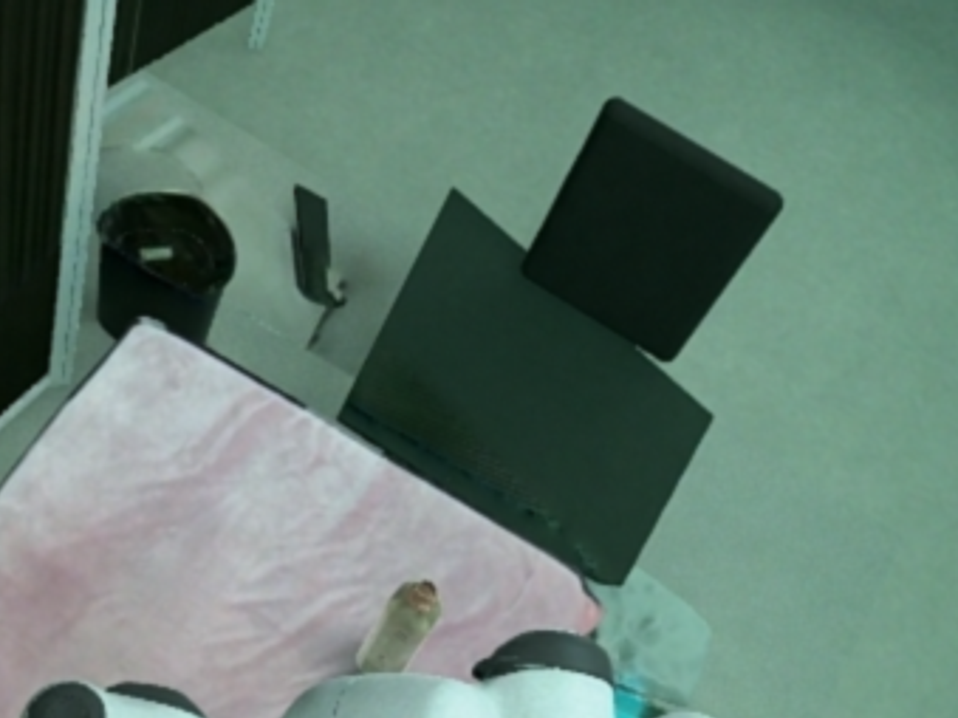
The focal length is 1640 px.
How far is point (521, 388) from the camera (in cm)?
262.6
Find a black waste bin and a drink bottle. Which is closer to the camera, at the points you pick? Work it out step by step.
Black waste bin: pixel (162, 264), depth ≈ 288.5 cm
Drink bottle: pixel (380, 654), depth ≈ 194.1 cm
Depths: 194.1 < 288.5
Closer: drink bottle
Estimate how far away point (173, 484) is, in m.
2.068
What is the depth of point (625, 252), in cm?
256.9
